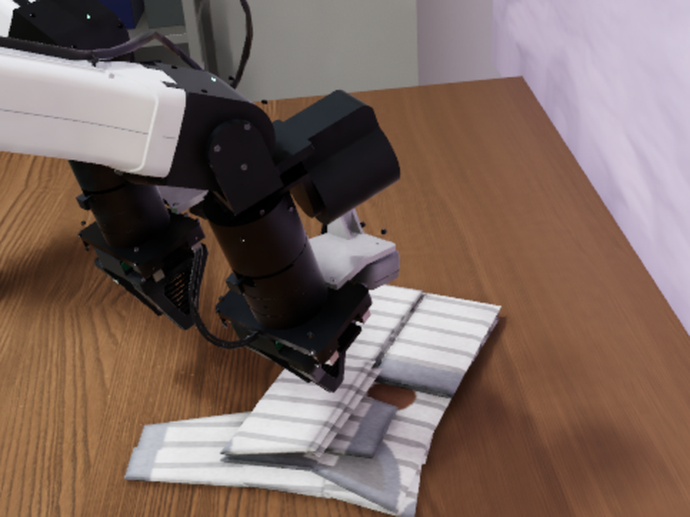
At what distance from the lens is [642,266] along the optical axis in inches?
39.87

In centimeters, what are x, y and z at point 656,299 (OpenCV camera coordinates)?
(30.4, 4.0, 96.0)

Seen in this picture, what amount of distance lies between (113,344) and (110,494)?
21.6 cm

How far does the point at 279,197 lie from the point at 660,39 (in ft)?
1.62

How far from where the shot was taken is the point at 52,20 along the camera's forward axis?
0.67 meters

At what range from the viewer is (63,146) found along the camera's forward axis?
518 millimetres

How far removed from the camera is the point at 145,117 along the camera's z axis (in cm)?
52.8

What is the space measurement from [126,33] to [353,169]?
223 millimetres

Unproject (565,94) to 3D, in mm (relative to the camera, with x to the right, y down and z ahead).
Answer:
(287, -214, 1277)

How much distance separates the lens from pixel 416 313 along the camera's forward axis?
0.93m

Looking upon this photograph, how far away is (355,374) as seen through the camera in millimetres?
836

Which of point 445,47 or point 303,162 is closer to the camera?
point 303,162

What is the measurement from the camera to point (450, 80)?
237.0 cm

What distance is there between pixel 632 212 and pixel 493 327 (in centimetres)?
23.3

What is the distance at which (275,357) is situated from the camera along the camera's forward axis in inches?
28.10

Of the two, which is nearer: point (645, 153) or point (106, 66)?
point (106, 66)

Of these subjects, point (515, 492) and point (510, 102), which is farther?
point (510, 102)
